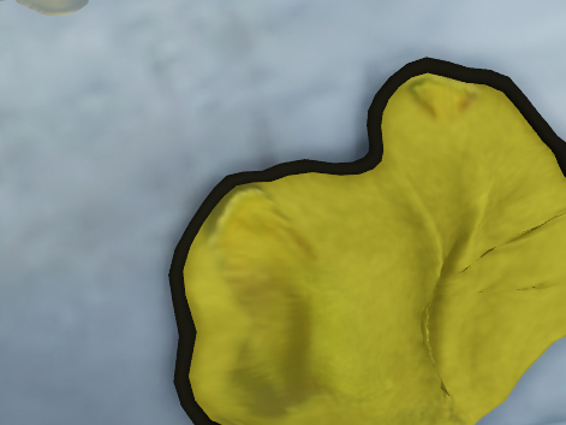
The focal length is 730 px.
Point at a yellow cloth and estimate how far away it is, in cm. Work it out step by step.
Position in the image: (357, 277)
Edges: (193, 422), (563, 139)
Size in the image = √((563 − 193)² + (422 − 139)²) = 466 px
Real size ≈ 20.7 cm
Depth = focal length × real size ÷ size in the image = 730 × 20.7 ÷ 466 = 32.4 cm
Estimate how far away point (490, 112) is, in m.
0.316
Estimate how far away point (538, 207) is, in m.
0.315
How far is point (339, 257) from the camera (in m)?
0.322
